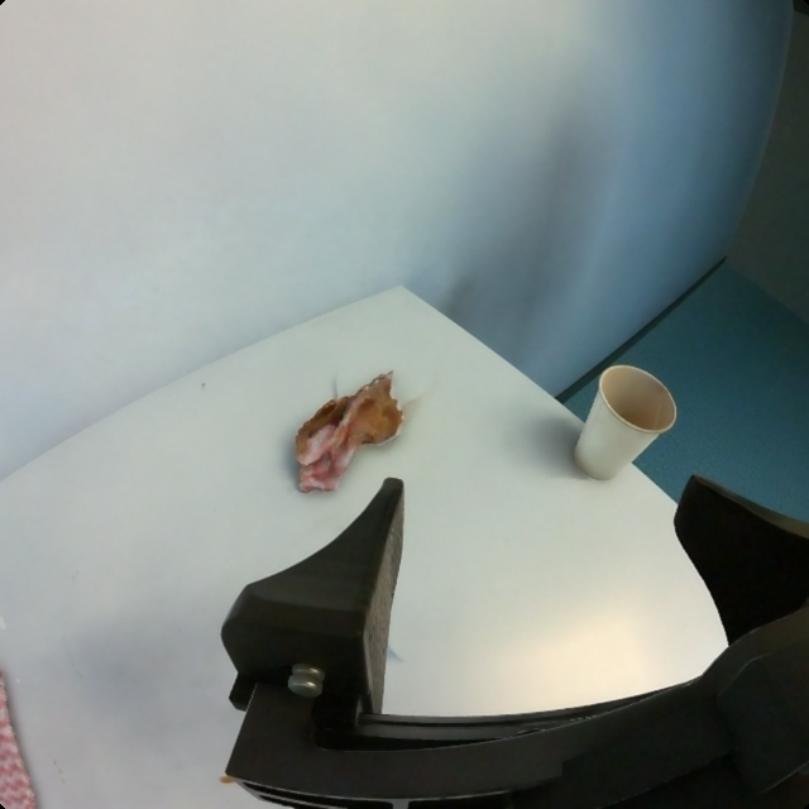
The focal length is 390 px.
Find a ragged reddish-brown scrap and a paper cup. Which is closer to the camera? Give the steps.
Ragged reddish-brown scrap: pixel (379, 415), depth ≈ 34.3 cm
Paper cup: pixel (622, 430), depth ≈ 26.5 cm
Comparison: 26.5 < 34.3
Closer: paper cup
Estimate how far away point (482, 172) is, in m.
0.479
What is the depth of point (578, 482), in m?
0.323
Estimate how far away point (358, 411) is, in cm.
33.5
